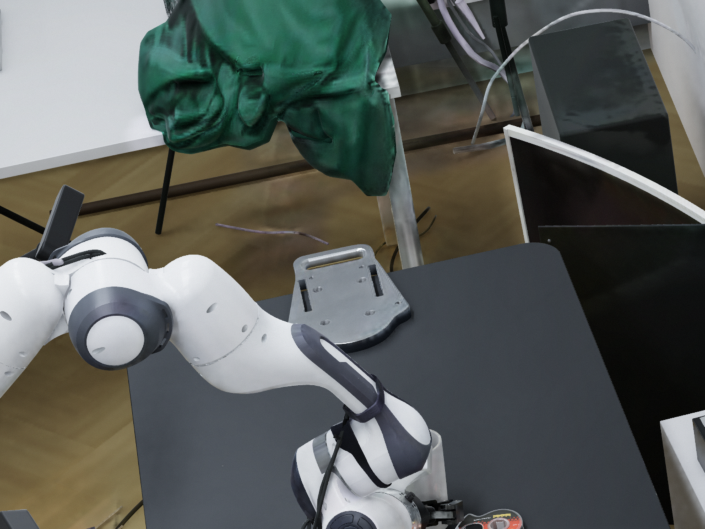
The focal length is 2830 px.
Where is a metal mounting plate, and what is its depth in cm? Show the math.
Location: (335, 312)
Edge pixels: (289, 312), (397, 288)
Span in pixels = sqrt((397 - 289)^2 + (312 - 288)^2) = 111 px
Physical span: about 17.0 cm
Depth = focal length * physical span / span in pixels = 2830 * 17.0 / 111 = 433.4 cm
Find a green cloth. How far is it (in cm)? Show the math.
Location: (198, 84)
Edge pixels: (141, 98), (389, 98)
Span in pixels = 389 - 141 = 248 px
Physical span: about 45.2 cm
Depth = focal length * physical span / span in pixels = 2830 * 45.2 / 248 = 515.8 cm
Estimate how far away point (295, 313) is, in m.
4.357
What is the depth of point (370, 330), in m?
4.278
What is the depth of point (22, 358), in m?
3.394
